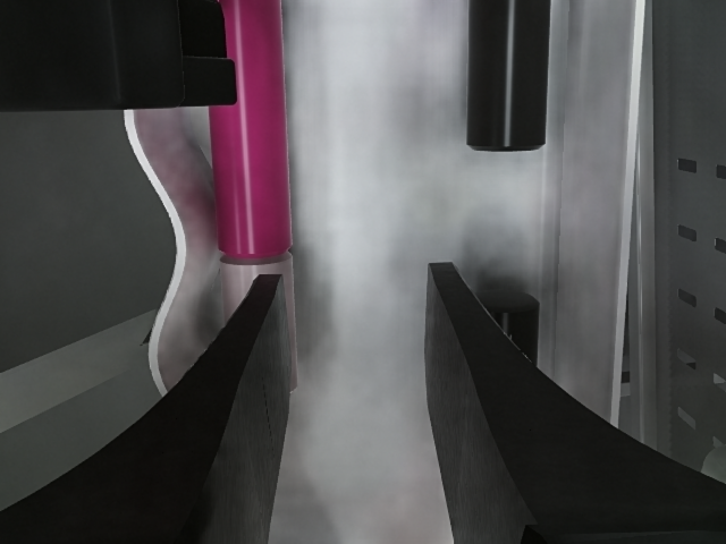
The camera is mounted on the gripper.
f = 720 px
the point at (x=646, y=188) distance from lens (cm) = 45
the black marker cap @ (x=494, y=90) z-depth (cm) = 13
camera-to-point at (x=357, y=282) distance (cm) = 16
